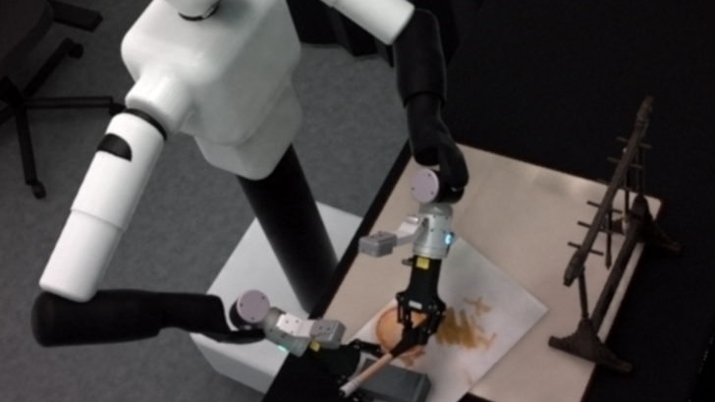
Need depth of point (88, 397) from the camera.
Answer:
9.1 feet.
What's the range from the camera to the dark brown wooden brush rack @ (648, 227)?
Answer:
5.8 feet.
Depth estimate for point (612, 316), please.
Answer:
5.8 feet.
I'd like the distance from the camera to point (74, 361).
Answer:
9.3 feet.
